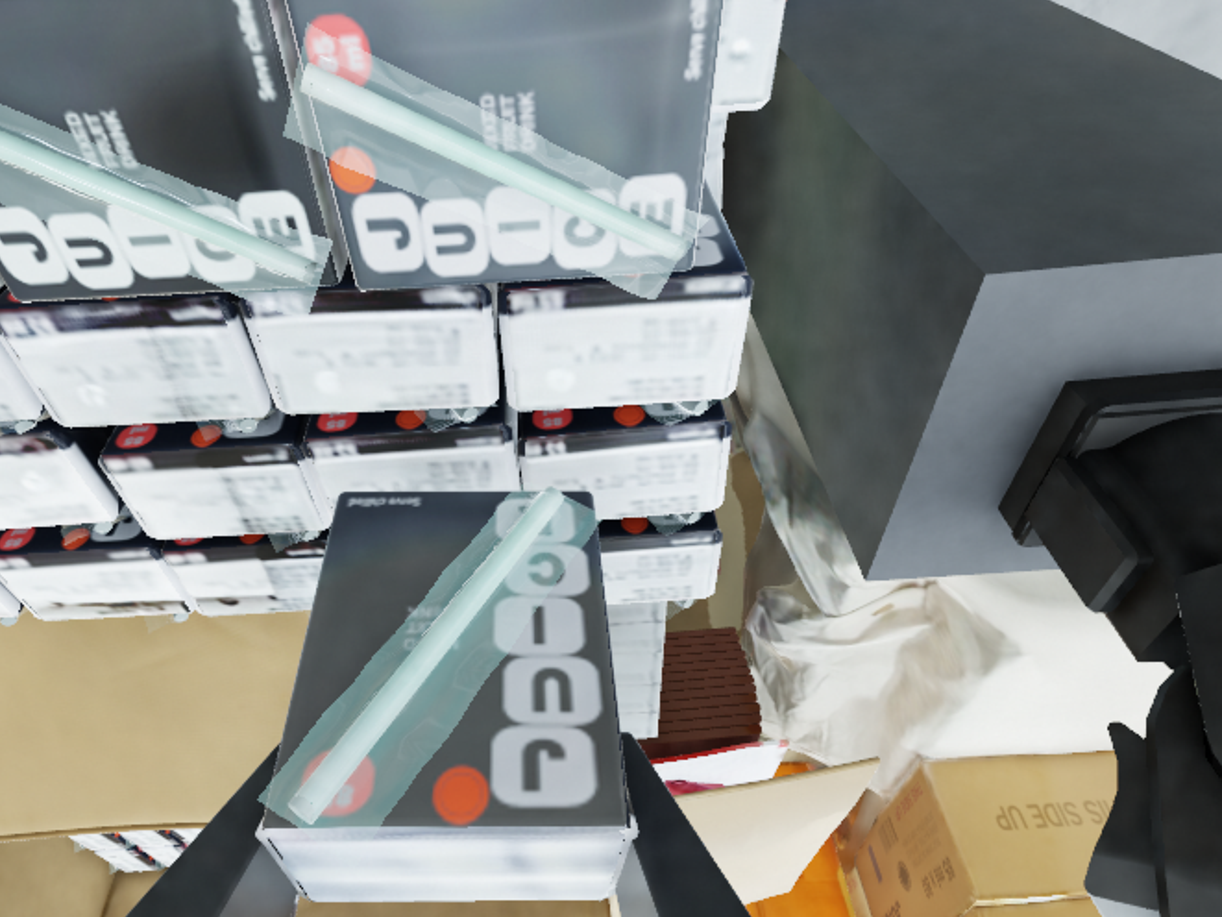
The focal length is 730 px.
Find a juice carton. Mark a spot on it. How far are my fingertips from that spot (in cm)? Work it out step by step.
Where the fingertips would meet: pixel (467, 742), depth ≈ 11.9 cm
Juice carton: pixel (470, 609), depth ≈ 11.0 cm
Forward = object depth − fingertip depth = 11.0 − 11.9 = -0.9 cm
Right of the fingertips ≈ 0.1 cm
Down from the fingertips ≈ -2.3 cm
Distance = √(forward² + right² + down²) = √((-0.9)² + 0.1² + (-2.3)²) = 2.5 cm
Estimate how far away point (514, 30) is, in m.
0.101
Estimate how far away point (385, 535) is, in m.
0.125
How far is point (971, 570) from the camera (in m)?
0.295
